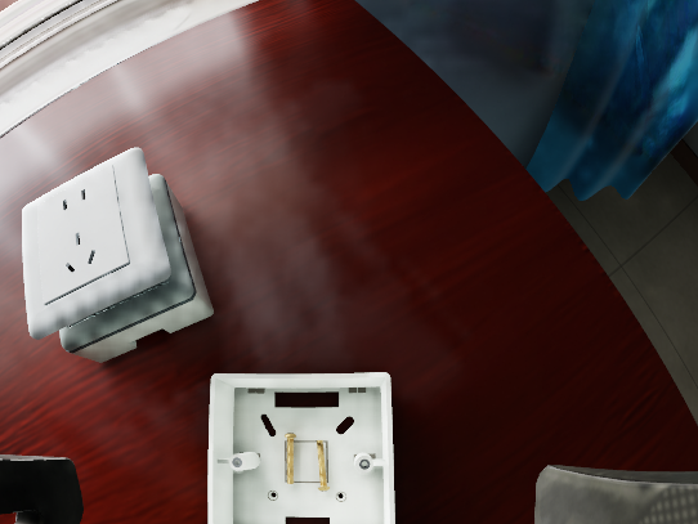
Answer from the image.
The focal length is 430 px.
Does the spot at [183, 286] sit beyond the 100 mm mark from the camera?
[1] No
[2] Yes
2
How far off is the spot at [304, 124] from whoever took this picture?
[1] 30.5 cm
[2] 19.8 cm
1
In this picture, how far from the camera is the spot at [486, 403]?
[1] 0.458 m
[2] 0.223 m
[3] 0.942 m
2
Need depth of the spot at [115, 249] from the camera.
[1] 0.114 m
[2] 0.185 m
2
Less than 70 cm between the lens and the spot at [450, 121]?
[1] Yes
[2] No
1
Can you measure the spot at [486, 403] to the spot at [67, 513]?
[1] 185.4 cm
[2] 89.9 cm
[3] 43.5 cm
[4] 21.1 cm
4
